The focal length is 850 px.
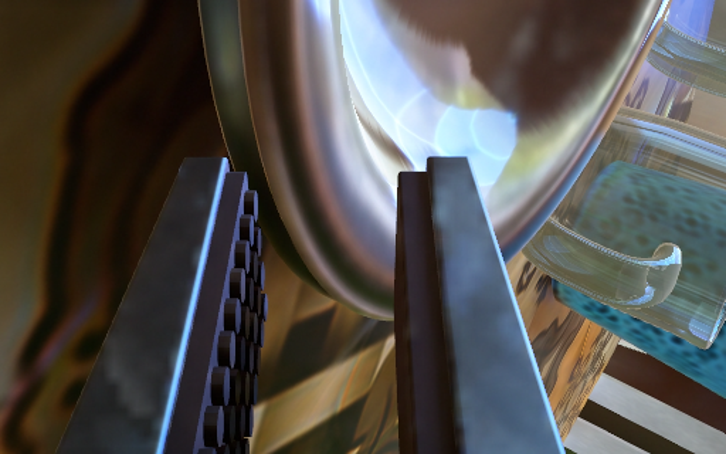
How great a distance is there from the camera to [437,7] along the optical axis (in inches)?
8.15

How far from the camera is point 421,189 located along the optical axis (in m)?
0.084

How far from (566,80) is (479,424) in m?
0.200

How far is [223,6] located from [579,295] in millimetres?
375

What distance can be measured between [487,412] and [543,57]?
0.198m

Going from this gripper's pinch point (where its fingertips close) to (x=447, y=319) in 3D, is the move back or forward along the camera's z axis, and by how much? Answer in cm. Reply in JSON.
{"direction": "back", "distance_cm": 2.3}

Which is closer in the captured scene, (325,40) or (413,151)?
(325,40)

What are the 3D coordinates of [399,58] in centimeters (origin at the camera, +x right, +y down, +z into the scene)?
(0.8, -3.9, 19.8)

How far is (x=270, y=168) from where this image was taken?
0.121 m

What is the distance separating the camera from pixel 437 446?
0.198 ft

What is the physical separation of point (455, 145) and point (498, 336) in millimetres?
152

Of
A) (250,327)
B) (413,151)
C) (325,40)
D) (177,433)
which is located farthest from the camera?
(413,151)

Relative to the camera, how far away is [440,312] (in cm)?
7.1

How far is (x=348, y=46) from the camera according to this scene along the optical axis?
0.569ft

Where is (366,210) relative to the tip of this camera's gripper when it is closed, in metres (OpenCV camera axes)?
(0.004, -0.006, 0.062)

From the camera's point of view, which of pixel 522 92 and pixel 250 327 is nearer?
pixel 250 327

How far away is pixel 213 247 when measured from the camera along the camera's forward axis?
7.8 centimetres

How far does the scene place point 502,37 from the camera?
0.237m

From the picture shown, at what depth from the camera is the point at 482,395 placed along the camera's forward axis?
0.207 ft

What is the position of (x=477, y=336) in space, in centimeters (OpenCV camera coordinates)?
(0.9, 0.9, 6.8)

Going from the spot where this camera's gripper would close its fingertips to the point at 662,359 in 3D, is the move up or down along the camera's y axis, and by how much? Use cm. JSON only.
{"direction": "down", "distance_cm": 6.6}

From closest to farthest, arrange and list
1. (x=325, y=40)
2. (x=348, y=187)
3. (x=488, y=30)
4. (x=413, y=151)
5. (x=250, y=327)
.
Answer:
(x=250, y=327) < (x=325, y=40) < (x=348, y=187) < (x=413, y=151) < (x=488, y=30)

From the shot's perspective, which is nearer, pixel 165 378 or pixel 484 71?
pixel 165 378

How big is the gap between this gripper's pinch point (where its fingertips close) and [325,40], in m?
0.042

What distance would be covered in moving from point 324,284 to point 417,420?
0.288 feet

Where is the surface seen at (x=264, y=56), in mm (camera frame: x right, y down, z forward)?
(-12, -22, 108)
